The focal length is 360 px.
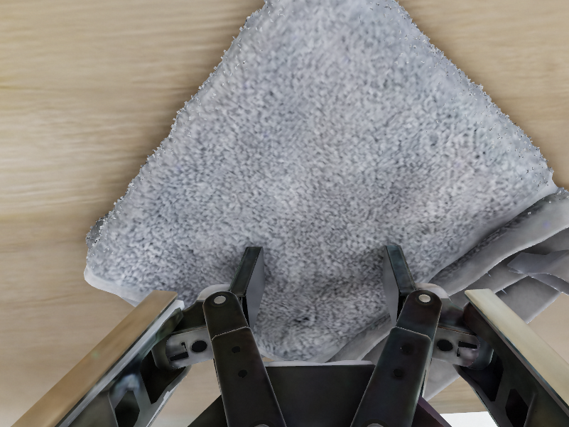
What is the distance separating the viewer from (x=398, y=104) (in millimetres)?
131

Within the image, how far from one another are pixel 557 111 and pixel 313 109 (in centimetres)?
10.5

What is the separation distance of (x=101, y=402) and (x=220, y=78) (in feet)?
0.34

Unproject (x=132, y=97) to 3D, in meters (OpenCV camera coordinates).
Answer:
(-0.061, -0.048, 0.159)

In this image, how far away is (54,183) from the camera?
18.0 cm

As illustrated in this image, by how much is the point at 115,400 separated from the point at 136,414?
1.4 cm

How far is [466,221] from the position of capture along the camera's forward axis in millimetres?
157

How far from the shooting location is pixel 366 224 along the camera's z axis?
16.2 cm

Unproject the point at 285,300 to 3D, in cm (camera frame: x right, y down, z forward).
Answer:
(0.1, 4.4, 18.1)

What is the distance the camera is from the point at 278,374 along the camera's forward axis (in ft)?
0.33

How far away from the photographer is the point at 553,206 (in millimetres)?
140

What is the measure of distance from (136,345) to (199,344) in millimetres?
23

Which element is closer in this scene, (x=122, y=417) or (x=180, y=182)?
(x=122, y=417)

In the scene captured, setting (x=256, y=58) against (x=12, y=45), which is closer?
(x=256, y=58)

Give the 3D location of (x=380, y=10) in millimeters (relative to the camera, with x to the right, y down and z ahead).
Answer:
(33, -68, 118)

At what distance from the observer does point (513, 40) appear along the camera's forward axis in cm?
13.2

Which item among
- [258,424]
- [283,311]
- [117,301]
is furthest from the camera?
[117,301]

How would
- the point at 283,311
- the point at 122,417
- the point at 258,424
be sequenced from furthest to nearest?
the point at 283,311 → the point at 122,417 → the point at 258,424

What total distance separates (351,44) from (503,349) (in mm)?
108

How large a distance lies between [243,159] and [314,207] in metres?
0.04

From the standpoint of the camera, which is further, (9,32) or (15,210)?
(15,210)

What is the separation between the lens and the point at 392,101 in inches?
5.14

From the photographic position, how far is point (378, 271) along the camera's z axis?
0.549 feet
